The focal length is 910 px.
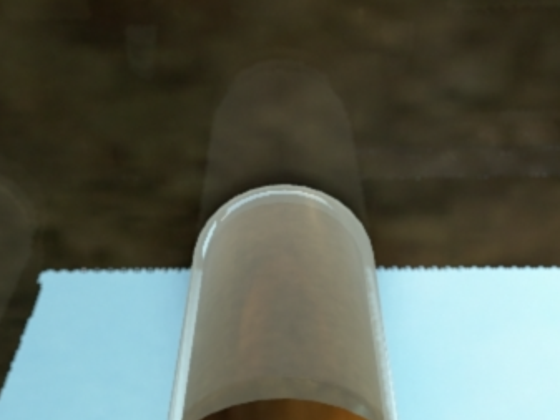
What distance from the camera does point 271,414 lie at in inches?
5.38

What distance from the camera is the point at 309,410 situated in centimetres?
13.8

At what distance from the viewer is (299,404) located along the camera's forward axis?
5.47 inches

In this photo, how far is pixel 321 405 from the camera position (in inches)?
5.49
